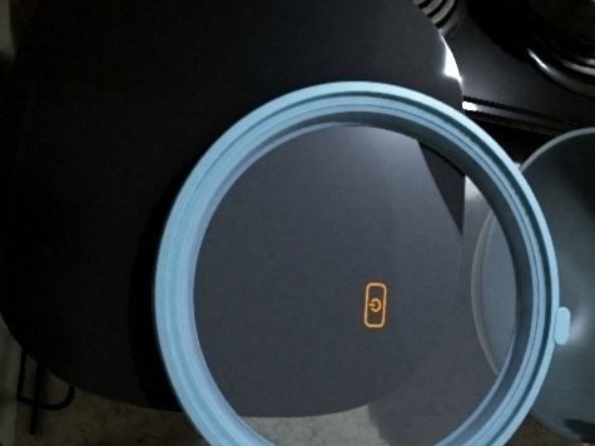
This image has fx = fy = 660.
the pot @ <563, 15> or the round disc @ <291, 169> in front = The round disc.
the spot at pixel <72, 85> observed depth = 31.6cm.
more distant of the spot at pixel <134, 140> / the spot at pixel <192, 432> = The spot at pixel <192, 432>.
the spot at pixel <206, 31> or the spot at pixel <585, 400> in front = The spot at pixel <206, 31>.
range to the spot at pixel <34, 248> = 30.3cm.
